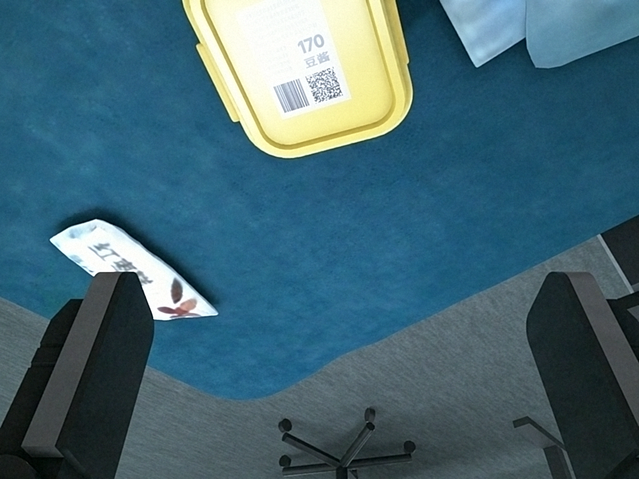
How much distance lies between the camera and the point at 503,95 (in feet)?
0.898

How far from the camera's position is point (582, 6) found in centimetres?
22.3

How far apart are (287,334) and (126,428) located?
13.09 inches

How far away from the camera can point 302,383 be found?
1.926 metres

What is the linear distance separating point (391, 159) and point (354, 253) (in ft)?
0.272

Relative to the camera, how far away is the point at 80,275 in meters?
0.376

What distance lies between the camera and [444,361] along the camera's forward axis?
1.819 meters

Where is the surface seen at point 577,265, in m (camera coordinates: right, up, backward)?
(0.759, -0.077, -1.465)

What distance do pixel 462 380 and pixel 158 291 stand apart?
5.766ft

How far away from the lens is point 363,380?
1.910m

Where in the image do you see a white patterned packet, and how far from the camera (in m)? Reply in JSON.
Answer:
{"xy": [92, 246], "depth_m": 0.329}

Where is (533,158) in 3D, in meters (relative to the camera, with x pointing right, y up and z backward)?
(0.130, 0.049, -0.302)

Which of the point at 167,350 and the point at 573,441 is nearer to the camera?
the point at 573,441

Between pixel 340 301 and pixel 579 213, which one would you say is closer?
pixel 579 213

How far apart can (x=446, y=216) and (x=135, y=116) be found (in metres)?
0.204

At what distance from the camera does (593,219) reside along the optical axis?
33.6 centimetres

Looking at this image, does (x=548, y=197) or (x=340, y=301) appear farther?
(x=340, y=301)

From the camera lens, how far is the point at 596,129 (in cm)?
28.9
